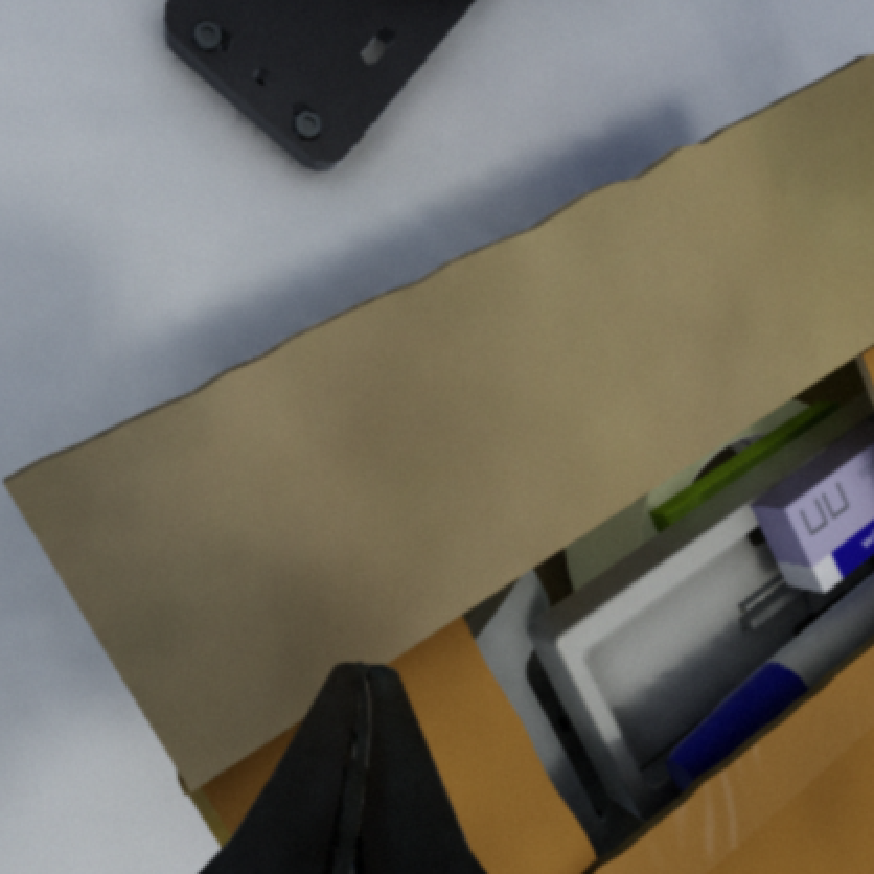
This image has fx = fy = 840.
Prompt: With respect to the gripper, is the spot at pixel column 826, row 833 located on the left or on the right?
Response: right

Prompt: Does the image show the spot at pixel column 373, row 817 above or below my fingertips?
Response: below

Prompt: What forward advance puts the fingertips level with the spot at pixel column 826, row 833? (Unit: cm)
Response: 7.0

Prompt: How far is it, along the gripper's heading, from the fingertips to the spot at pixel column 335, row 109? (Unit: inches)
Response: 8.3

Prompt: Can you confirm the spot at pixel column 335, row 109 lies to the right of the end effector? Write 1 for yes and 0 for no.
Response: 0

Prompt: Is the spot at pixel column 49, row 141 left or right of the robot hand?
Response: left

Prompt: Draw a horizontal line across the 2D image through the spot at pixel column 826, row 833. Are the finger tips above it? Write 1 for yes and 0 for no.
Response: 1

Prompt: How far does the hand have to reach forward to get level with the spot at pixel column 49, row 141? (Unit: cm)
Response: 19.3

